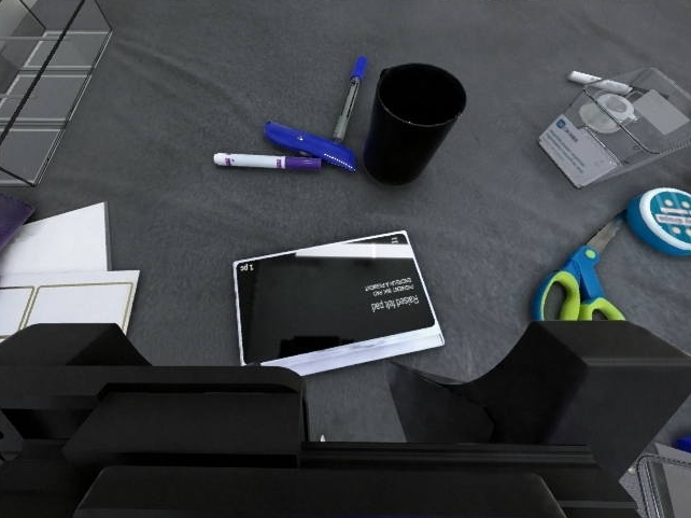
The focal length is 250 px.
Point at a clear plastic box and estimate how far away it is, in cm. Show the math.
Position in the image: (659, 119)
Edges: (608, 77), (644, 165)
Apparent size = √((644 - 608)² + (165 - 77)²) = 95 px
Actual size ≈ 10.5 cm
Depth = focal length × actual size / apparent size = 250 × 10.5 / 95 = 27.6 cm
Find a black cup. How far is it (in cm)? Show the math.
Position in the image: (399, 126)
Edges: (370, 117), (448, 133)
Apparent size = √((448 - 370)² + (133 - 117)²) = 80 px
Actual size ≈ 7.6 cm
Depth = focal length × actual size / apparent size = 250 × 7.6 / 80 = 23.8 cm
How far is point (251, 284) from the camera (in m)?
0.260
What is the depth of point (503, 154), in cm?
33.9
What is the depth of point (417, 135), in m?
0.230
